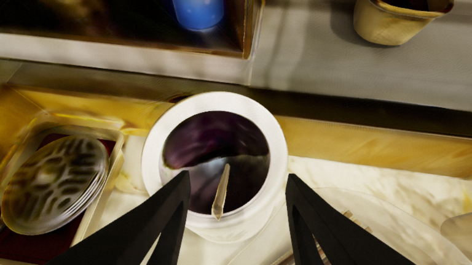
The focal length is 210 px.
Question: lateral offset of the thin brown stick at 216,207 from the end effector's fingertips.
Answer: I'd say 14 millimeters left.

Question: from the fingertips, is the point at 267,136 under 40 millimeters away
Yes or no?
Answer: no

Question: What is the two-direction offset between the gripper axis and the point at 163,18?
Answer: Translate 92 millimeters left and 61 millimeters up.

Question: What's the sideways correction so the jaws line up with the point at 401,161?
Answer: Probably 238 millimeters right.

Question: How far is the thin brown stick at 216,207 in front of your fingers, counting only the direction they point?
Answer: I'd say 12 millimeters.

Question: Would a 110 millimeters advance of the TCP along its approach vector fall short of the point at 401,161? Yes or no?
Answer: yes

